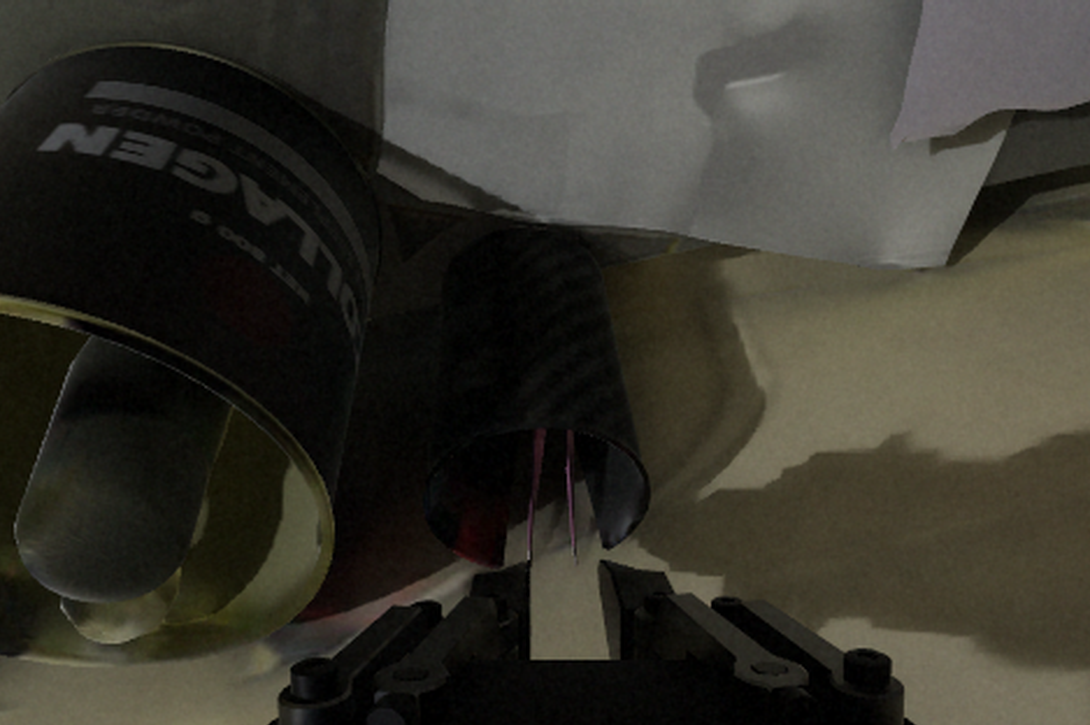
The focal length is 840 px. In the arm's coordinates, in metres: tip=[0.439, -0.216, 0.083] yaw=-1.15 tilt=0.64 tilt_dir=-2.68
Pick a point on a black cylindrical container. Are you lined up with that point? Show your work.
Black cylindrical container: pixel (540, 305)
Going straight down, the gripper lands at: (548, 359)
Error right in the image ≈ -0.003 m
Error up in the image ≈ 0.032 m
Image right, in the arm's axes = (cos(yaw), sin(yaw)) = (cos(-1.15), sin(-1.15)) = (0.408, -0.913)
Image up, in the arm's axes = (-sin(yaw), cos(yaw)) = (0.913, 0.408)
Move = error right · image right + error up · image up = -0.003 · (0.408, -0.913) + 0.032 · (0.913, 0.408) = (0.028, 0.016) m
New position = tip + move = (0.439, -0.216) + (0.028, 0.016) = (0.467, -0.200) m
Distance to move = √(0.028² + 0.016²) = 0.032 m
Lined up (within 0.02 m)? 0.032 ≥ 0.02, so no
